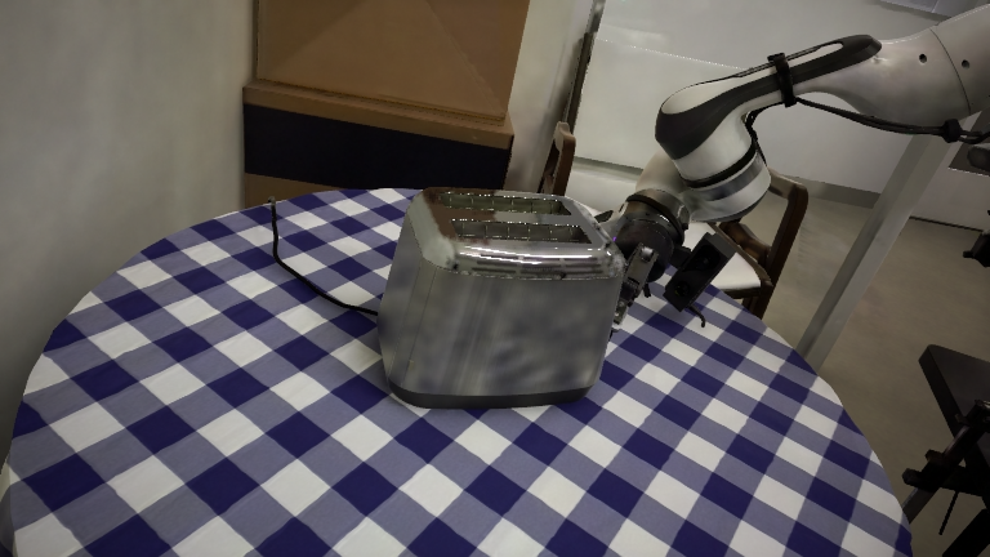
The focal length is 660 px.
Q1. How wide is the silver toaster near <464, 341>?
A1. ~0.240 m

